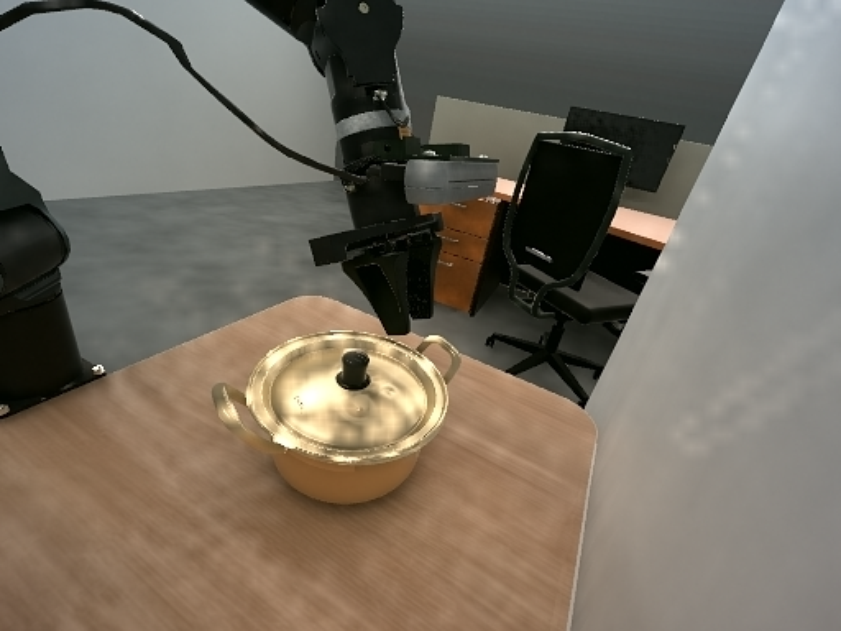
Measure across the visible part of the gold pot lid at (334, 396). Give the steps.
Actual span ≈ 16.2 cm
Opposite edges: (246, 396), (448, 396)
Apparent span = 448 − 246 = 202 px
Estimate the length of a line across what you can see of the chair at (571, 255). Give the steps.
Actual span ≈ 101.3 cm
Opposite edges: (553, 369), (592, 134)
Apparent span = √((592 − 553)² + (369 − 134)²) = 238 px
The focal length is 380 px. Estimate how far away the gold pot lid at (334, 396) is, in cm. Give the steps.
Depth = focal length × actual span ÷ apparent span = 380 × 16.2 ÷ 202 = 30.5 cm
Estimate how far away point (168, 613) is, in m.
0.22
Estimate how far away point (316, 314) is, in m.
0.55
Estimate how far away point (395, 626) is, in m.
0.23
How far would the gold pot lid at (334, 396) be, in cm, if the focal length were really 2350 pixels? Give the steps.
Depth = focal length × actual span ÷ apparent span = 2350 × 16.2 ÷ 202 = 188.5 cm
